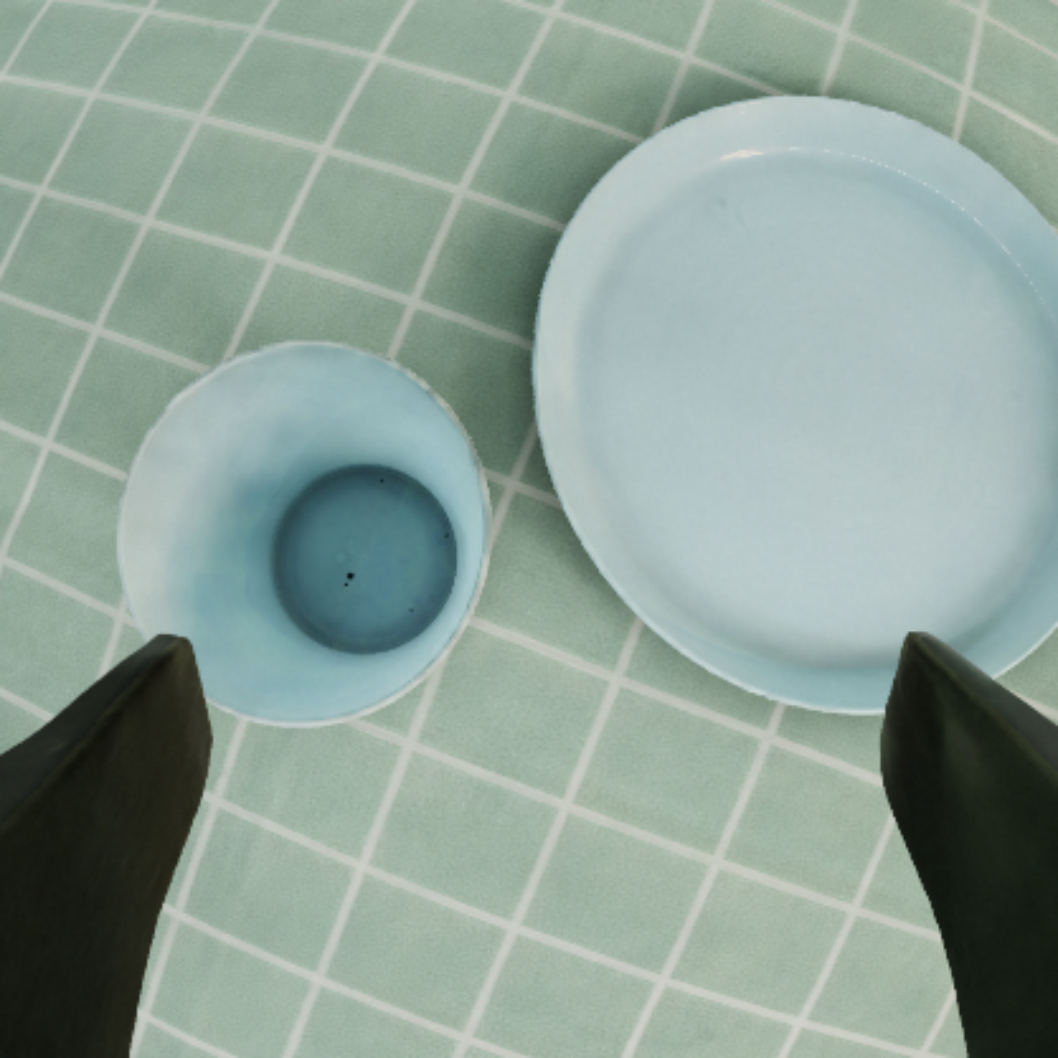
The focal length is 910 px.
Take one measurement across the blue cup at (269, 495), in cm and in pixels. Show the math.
True span ~ 7.7 cm
Edge pixels: (172, 398), (438, 664)
Span in the image = sqrt((438 - 172)**2 + (664 - 398)**2) = 376 px
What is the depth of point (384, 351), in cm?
25.4
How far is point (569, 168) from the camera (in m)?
0.256
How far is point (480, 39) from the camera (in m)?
0.258
